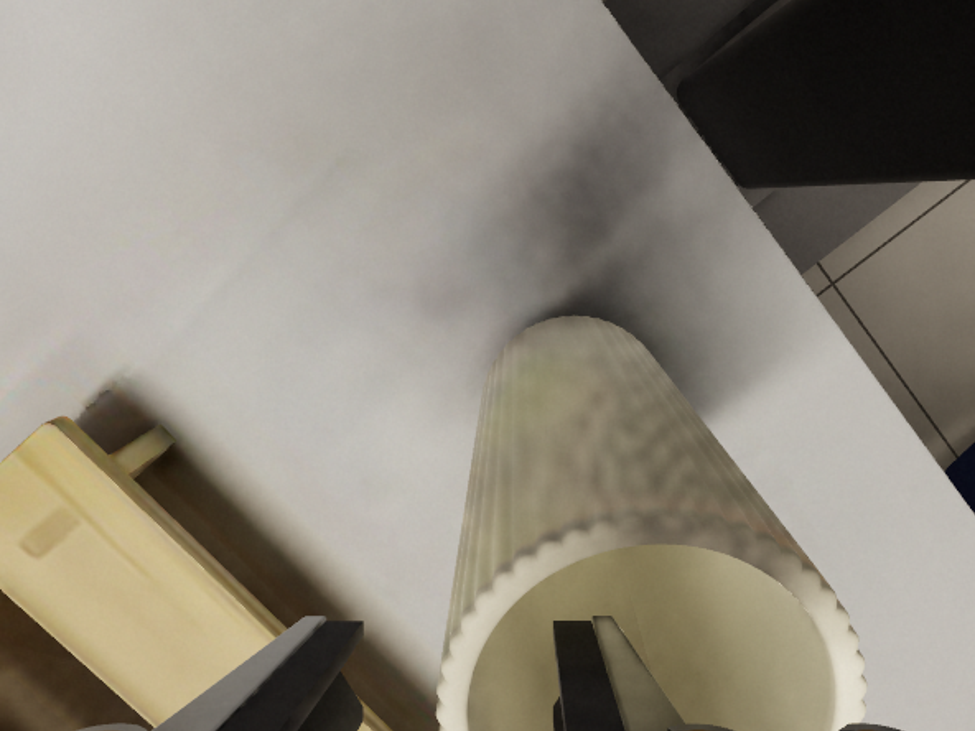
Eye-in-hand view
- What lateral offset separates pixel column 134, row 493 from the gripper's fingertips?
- left by 13.2 centimeters
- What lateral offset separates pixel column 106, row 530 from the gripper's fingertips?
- left by 14.2 centimeters
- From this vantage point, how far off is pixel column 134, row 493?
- 28.6 centimeters
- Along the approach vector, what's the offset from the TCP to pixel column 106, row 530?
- 13.4 centimeters
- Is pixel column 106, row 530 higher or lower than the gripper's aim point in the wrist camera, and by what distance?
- up by 0.6 centimeters
